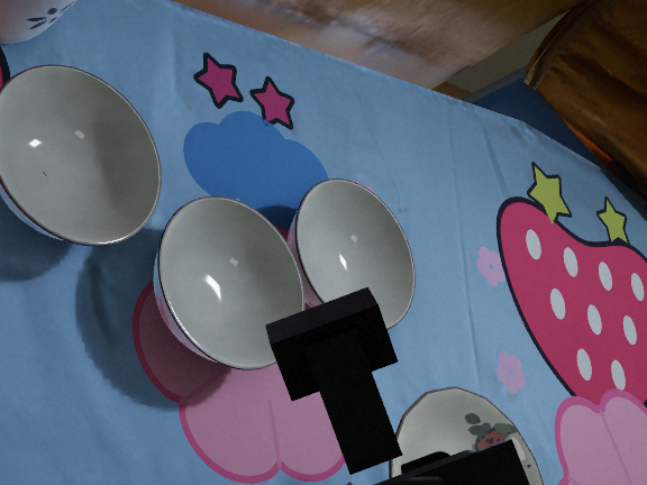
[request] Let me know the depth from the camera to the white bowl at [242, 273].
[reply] roughly 58.3 cm
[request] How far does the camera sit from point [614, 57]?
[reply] roughly 88.3 cm
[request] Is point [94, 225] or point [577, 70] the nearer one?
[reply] point [94, 225]
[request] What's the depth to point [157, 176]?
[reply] roughly 53.6 cm
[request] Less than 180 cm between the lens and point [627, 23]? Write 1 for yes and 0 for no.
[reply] 1
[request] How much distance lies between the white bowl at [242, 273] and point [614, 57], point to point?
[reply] roughly 43.9 cm
